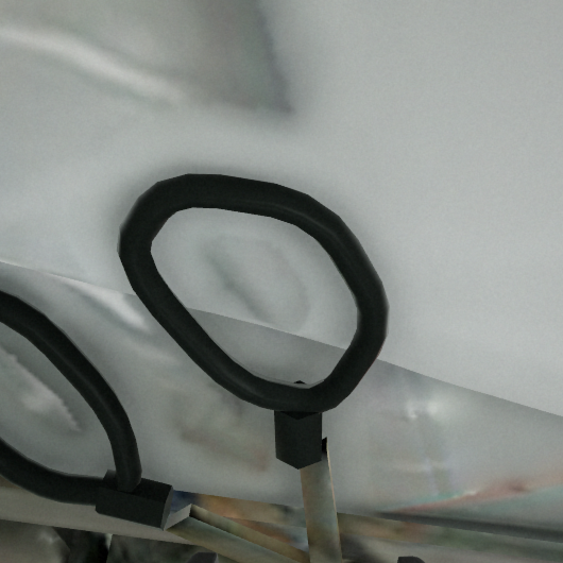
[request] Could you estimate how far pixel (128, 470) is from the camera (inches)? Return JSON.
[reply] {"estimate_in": 5.7}
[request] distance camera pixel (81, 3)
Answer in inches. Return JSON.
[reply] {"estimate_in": 4.1}
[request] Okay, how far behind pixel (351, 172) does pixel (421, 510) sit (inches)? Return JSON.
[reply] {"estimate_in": 1.9}
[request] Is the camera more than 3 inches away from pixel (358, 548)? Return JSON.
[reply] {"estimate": true}
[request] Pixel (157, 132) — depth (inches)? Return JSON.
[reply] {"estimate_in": 4.3}
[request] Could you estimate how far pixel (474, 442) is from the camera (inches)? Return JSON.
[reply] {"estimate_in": 6.0}
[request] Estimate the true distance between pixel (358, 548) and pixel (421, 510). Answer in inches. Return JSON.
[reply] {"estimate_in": 0.6}
